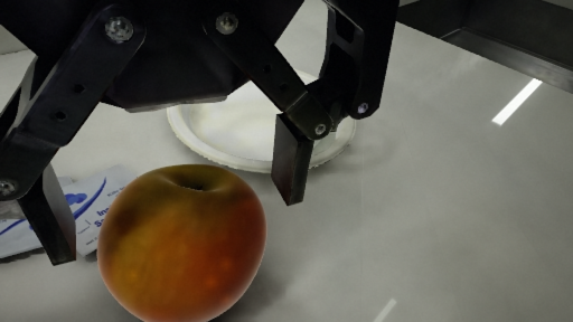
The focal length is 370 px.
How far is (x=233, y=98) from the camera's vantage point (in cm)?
32.4

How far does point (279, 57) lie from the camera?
0.349ft

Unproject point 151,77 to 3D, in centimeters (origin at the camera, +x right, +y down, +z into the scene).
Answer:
(-3.8, -2.3, 10.2)

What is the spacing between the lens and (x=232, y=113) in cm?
30.7

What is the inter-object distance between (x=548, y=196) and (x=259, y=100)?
24.5cm

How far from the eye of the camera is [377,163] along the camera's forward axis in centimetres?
28.3

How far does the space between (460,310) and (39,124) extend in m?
0.210

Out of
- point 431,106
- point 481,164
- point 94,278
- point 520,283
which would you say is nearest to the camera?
point 94,278

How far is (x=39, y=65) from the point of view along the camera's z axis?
4.22 inches

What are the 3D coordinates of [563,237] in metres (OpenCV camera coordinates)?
(0.189, 0.052, 0.249)

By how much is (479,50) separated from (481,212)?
736 millimetres

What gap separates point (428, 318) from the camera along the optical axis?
193 mm

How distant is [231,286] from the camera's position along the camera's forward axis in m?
0.153

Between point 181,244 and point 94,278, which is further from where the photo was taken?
point 94,278

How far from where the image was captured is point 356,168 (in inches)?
10.88

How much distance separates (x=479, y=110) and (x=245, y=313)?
1.019ft

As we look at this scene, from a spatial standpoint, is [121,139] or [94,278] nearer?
[94,278]
